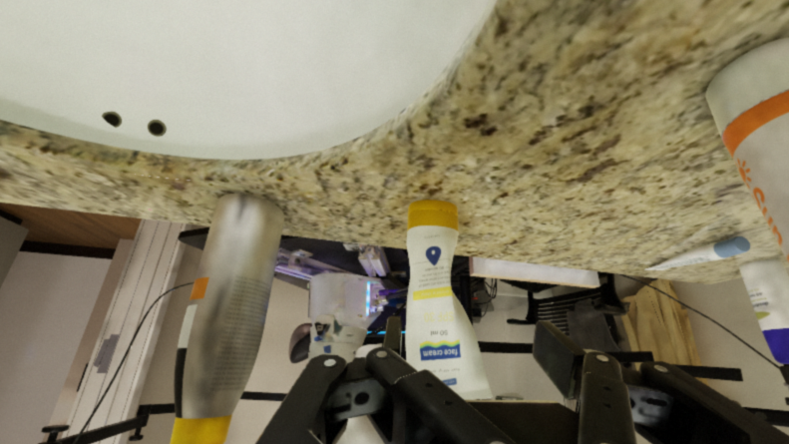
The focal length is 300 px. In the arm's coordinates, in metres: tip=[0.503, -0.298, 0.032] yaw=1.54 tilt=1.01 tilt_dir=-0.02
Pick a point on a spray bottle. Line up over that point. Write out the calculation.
Spray bottle: pixel (212, 315)
Going straight down, the gripper lands at: (459, 163)
Error right in the picture ≈ -0.169 m
Error up in the picture ≈ -0.046 m
Picture right, in the arm's axes = (cos(yaw), sin(yaw)) = (cos(1.54), sin(1.54)) = (0.031, 1.000)
Picture up, in the arm's axes = (-sin(yaw), cos(yaw)) = (-1.000, 0.031)
Move = error right · picture right + error up · picture up = -0.169 · (0.031, 1.000) + (-0.046) · (-1.000, 0.031) = (0.041, -0.170) m
Goal = tip + move = (0.503, -0.298) + (0.041, -0.170) = (0.544, -0.468) m
Distance to move = √(0.041² + (-0.170)²) = 0.175 m
Lined up before the move (within 0.02 m)? 0.175 ≥ 0.02, so no
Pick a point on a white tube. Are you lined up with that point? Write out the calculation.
White tube: pixel (433, 350)
Going straight down, the gripper lands at: (459, 163)
Error right in the picture ≈ -0.012 m
Error up in the picture ≈ -0.058 m
Picture right, in the arm's axes = (cos(yaw), sin(yaw)) = (cos(1.54), sin(1.54)) = (0.031, 1.000)
Picture up, in the arm's axes = (-sin(yaw), cos(yaw)) = (-1.000, 0.031)
Move = error right · picture right + error up · picture up = -0.012 · (0.031, 1.000) + (-0.058) · (-1.000, 0.031) = (0.058, -0.014) m
Goal = tip + move = (0.503, -0.298) + (0.058, -0.014) = (0.561, -0.312) m
Distance to move = √(0.058² + (-0.014)²) = 0.060 m
Lined up (within 0.02 m)? 0.060 ≥ 0.02, so no
